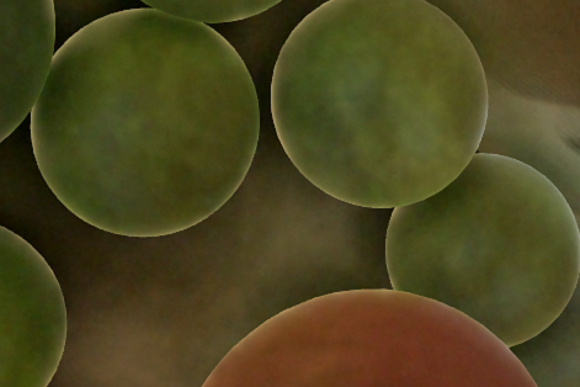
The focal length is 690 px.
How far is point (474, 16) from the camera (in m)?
0.107
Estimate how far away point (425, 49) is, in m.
0.098
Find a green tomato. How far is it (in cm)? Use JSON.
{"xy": [354, 93], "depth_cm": 9.8}
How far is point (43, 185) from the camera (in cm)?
11.6
